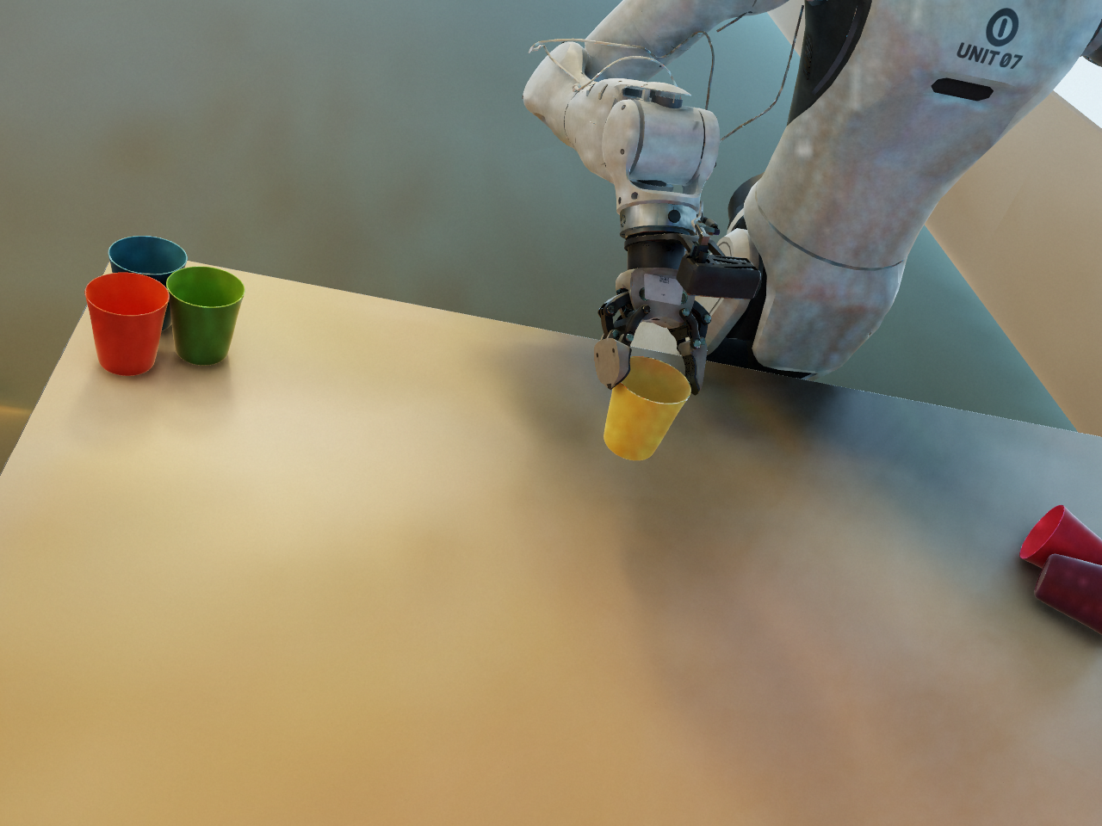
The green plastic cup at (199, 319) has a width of 6.8 cm.
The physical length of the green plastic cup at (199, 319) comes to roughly 10.4 cm.
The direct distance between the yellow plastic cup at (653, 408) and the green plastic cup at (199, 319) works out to 47.1 cm.
